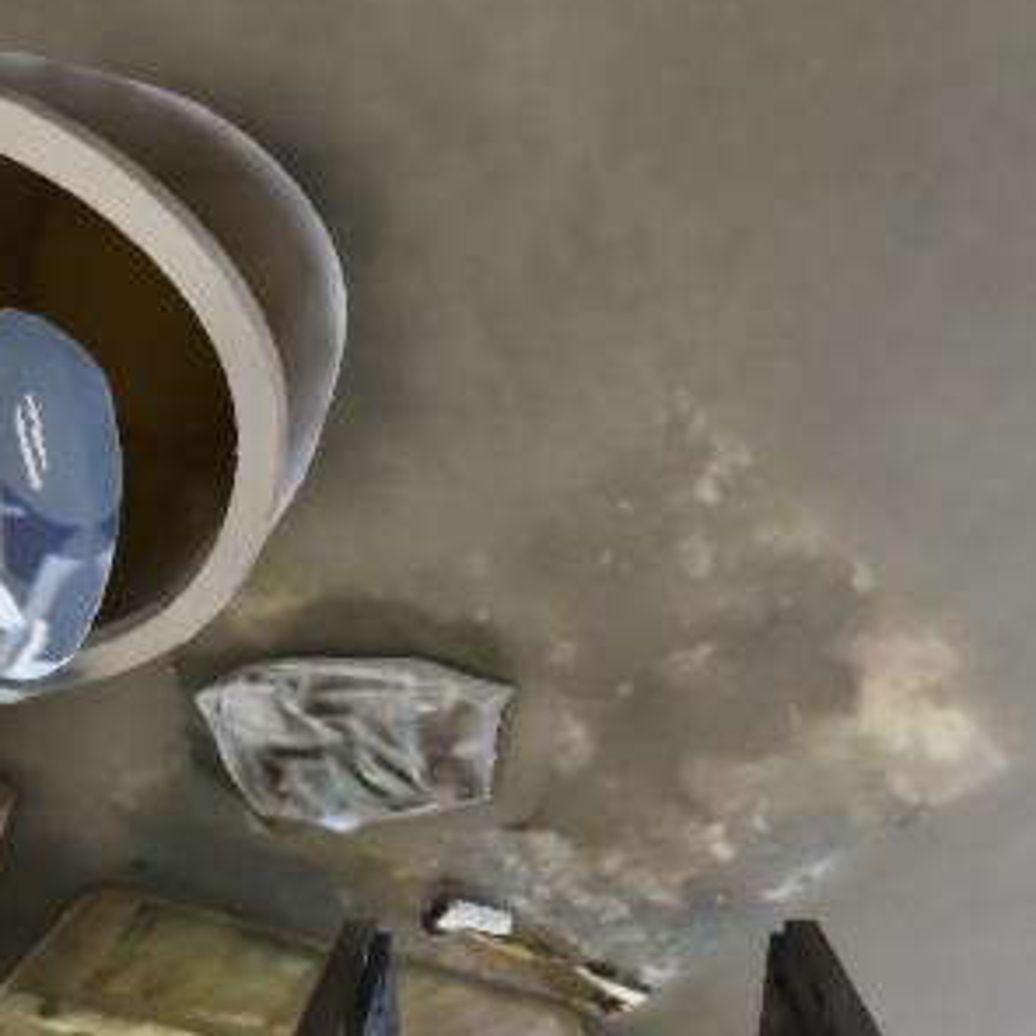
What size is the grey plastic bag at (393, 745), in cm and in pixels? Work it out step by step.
Real span ≈ 23.4 cm
Endpoints: (217, 745), (492, 745)
Apparent span = 492 − 217 = 275 px
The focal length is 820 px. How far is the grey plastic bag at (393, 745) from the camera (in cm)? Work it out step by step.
Distance from the camera = focal length × real span / apparent span = 820 × 23.4 / 275 = 69.8 cm
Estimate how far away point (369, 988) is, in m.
0.091
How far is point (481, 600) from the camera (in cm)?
64.6
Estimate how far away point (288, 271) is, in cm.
36.2
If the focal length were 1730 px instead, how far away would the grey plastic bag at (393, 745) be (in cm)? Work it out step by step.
Distance from the camera = focal length × real span / apparent span = 1730 × 23.4 / 275 = 147.2 cm
